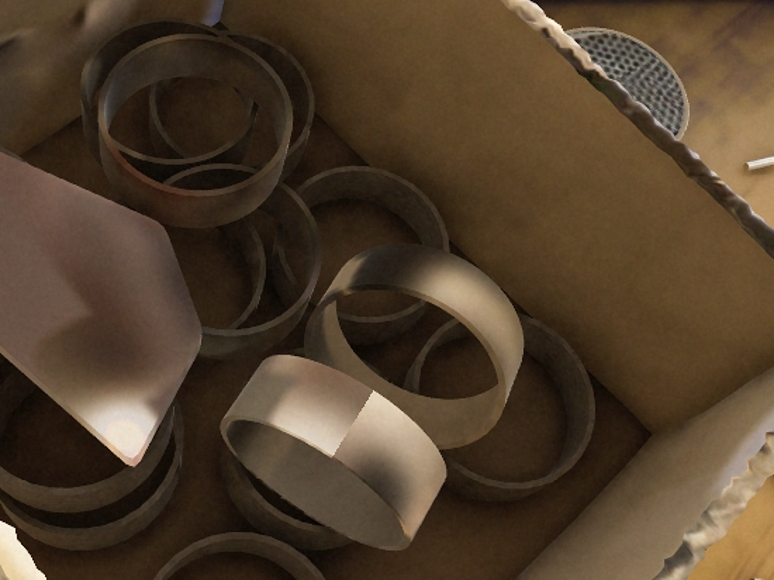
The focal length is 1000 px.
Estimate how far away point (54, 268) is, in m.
0.381
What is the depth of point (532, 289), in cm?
48.2
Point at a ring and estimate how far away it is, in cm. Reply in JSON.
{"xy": [441, 268], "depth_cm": 37.5}
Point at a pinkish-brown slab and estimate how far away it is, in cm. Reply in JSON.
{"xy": [4, 251], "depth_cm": 37.7}
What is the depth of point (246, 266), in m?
0.491
